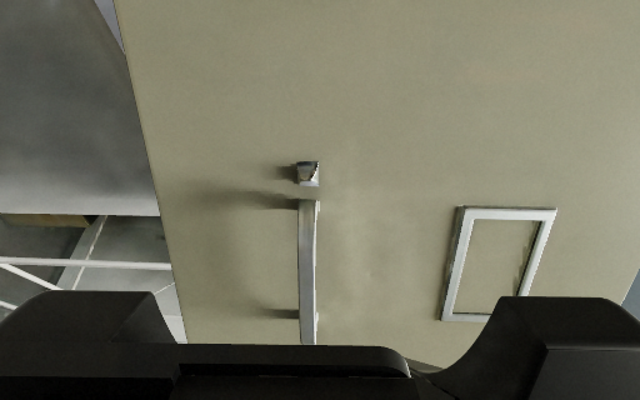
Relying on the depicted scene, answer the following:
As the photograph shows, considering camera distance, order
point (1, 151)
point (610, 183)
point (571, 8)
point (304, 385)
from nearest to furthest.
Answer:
point (304, 385) < point (571, 8) < point (610, 183) < point (1, 151)

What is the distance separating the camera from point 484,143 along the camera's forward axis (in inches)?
6.88

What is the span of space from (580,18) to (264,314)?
0.798 feet

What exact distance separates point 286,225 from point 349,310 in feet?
0.257

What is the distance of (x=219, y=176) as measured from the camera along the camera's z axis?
188mm

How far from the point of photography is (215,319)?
233 mm

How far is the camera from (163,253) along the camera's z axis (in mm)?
1449

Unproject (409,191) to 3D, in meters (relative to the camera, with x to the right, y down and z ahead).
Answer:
(0.052, -0.005, 0.188)

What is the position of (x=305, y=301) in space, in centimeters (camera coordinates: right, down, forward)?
(-0.8, 5.8, 18.4)

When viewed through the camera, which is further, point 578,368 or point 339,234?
point 339,234

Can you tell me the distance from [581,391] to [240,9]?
17.5 cm

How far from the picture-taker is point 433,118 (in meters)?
0.170

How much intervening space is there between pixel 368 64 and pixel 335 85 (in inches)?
0.74

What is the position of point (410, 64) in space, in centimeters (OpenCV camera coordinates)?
(4.5, -6.7, 16.0)

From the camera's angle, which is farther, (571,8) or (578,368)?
(571,8)

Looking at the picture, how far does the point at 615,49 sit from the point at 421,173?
105 millimetres

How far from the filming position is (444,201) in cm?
19.0

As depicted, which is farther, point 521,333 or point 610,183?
point 610,183

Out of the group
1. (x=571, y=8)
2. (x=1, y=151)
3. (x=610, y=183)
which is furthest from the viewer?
(x=1, y=151)

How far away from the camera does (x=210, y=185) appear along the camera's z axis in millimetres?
190

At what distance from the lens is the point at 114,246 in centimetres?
146.8

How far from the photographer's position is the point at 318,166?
0.181 meters

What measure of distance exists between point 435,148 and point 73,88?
1.784ft
